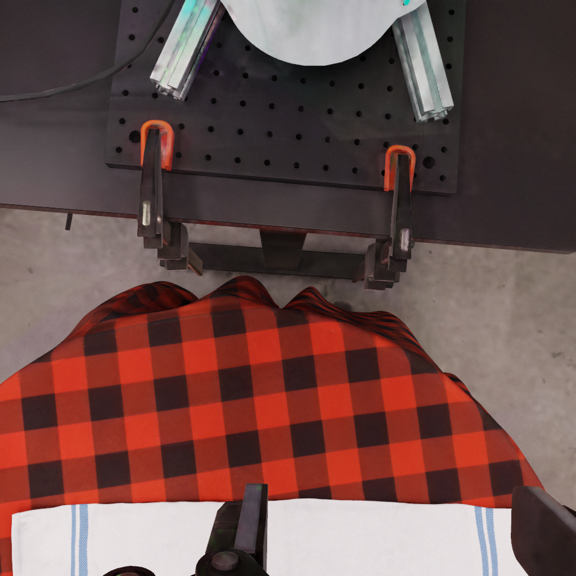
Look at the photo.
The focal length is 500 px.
**Question:** Please report the distance between the fingertips and the point at 509,77. In cm, please.
**Answer:** 43.5 centimeters

**Question:** What depth does the camera see the point at 75,187 at? In cm, please.
**Answer:** 44.0 centimeters

**Question:** In the direction the fingers point, how far is the point at 279,187 ahead of the jaws? In cm, please.
**Answer:** 29.6 centimeters

**Question:** Lateral shift needed to align the end effector with the point at 279,187? In cm, please.
**Answer:** left 3.3 centimeters

